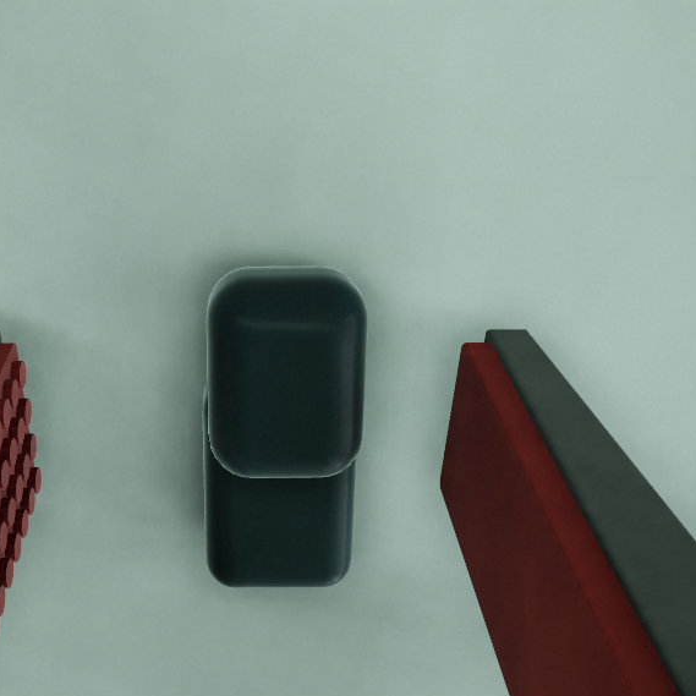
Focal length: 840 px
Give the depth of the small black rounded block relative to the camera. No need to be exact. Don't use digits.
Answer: four inches
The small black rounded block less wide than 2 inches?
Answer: yes
